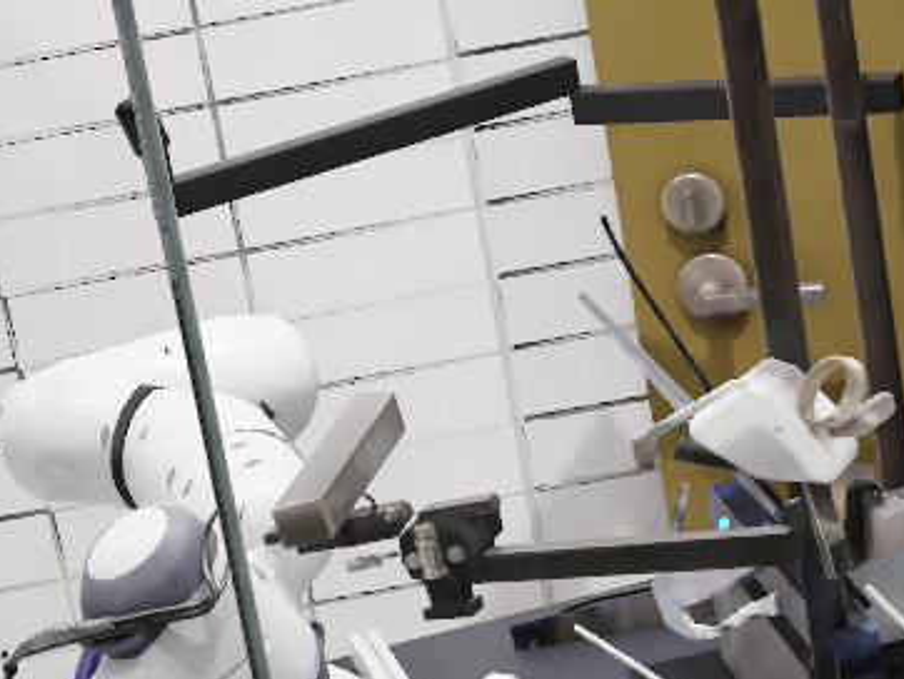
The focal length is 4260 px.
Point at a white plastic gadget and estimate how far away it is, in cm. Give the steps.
Position in the image: (760, 413)
Opposite edges: (748, 473), (780, 362)
Apparent span = sqrt((780 - 748)^2 + (473 - 362)^2) = 116 px
True span ≈ 8.3 cm
Depth = focal length * true span / apparent span = 4260 * 8.3 / 116 = 304.8 cm
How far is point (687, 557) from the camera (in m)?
2.897
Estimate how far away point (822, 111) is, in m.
3.795
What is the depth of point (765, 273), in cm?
310.8
